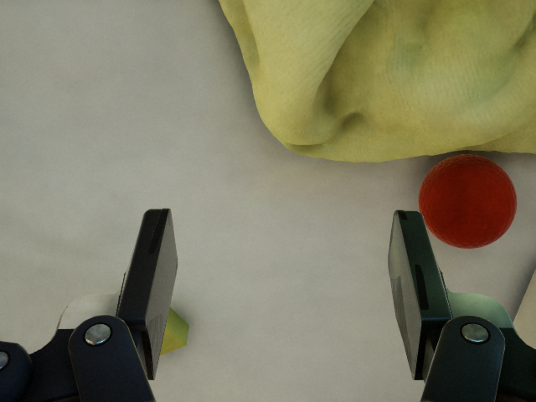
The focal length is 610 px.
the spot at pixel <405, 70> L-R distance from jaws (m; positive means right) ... +0.047
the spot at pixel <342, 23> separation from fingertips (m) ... 0.081
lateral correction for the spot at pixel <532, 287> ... right
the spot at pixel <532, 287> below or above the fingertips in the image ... below
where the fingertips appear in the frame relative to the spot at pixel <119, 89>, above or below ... below
